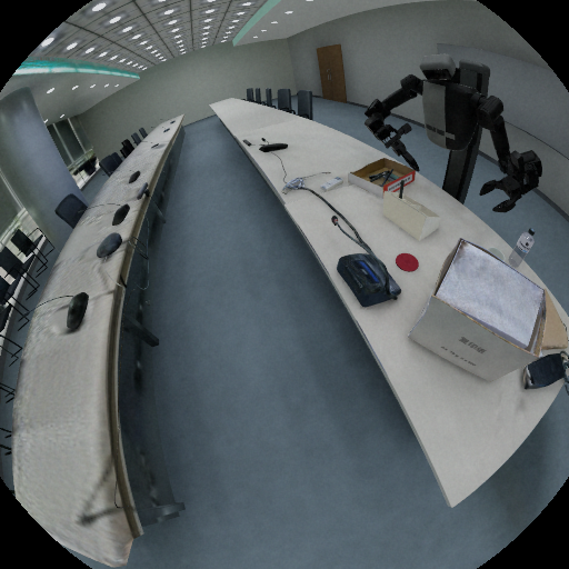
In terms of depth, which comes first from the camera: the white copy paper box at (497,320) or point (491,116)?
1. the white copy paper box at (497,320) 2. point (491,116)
1

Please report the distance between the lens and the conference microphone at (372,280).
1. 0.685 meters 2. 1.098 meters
1

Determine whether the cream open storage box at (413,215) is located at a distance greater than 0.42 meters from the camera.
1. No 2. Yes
2

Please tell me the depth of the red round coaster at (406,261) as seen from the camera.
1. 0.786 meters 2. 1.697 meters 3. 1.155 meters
1

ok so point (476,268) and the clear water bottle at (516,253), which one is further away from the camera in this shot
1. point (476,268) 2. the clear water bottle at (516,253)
2

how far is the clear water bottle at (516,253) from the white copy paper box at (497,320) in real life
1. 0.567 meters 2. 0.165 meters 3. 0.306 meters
1

